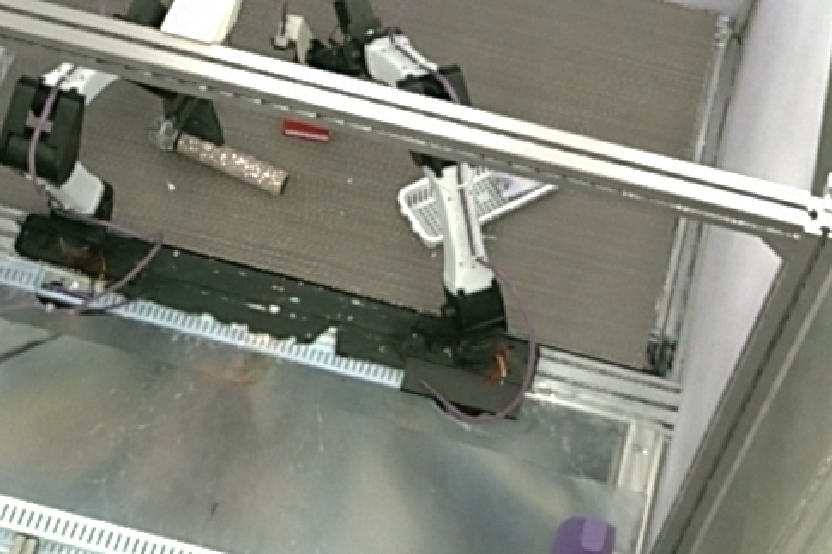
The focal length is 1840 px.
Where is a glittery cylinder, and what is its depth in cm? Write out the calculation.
Location: (253, 170)
Edges: (149, 126), (284, 187)
Size in pixels = sqrt((284 - 149)**2 + (187 - 126)**2) = 148 px
Actual size ~ 23.5 cm
Distance from the camera = focal length * actual size / size in pixels = 1840 * 23.5 / 148 = 292.2 cm
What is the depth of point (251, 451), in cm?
262.6
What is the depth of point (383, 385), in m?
2.705
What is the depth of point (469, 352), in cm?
267.7
